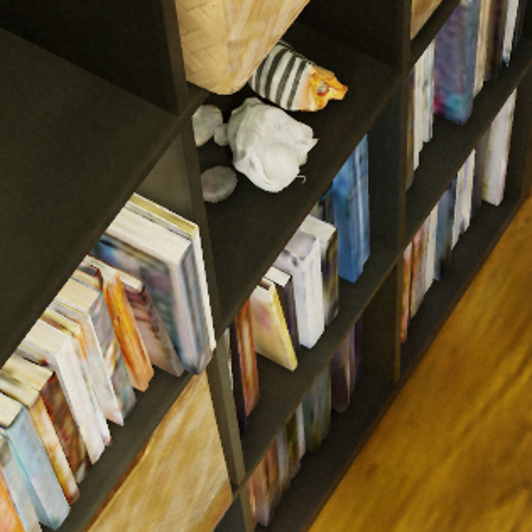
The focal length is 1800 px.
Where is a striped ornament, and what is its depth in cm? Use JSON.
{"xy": [289, 66], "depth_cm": 176.3}
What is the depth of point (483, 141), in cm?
239.5
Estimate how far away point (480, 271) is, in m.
2.567
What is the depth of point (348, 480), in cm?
244.2
